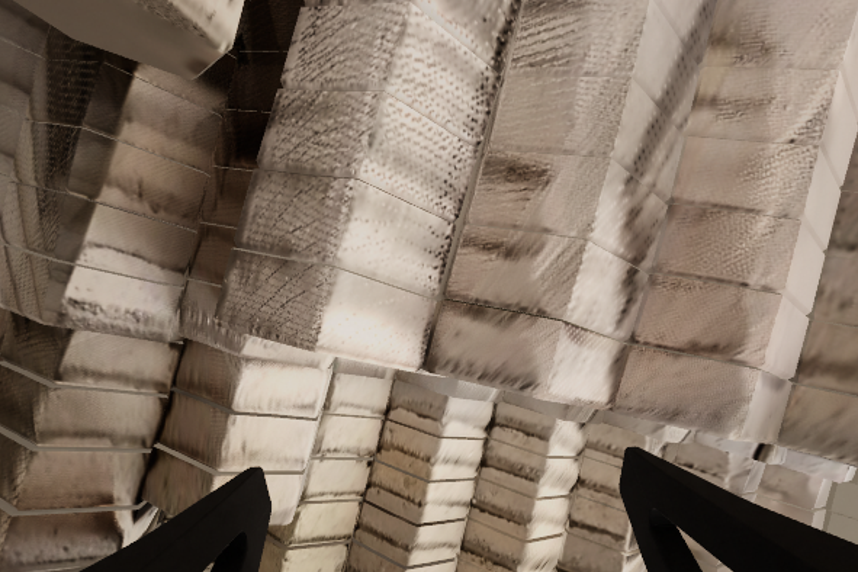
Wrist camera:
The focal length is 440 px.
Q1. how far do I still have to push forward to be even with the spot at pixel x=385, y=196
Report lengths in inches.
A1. 11.9 inches

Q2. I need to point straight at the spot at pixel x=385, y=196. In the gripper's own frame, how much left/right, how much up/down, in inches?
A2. left by 1.4 inches and up by 1.1 inches

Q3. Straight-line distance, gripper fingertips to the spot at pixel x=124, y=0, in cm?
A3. 44.7 centimeters

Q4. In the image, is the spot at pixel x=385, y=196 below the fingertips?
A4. no

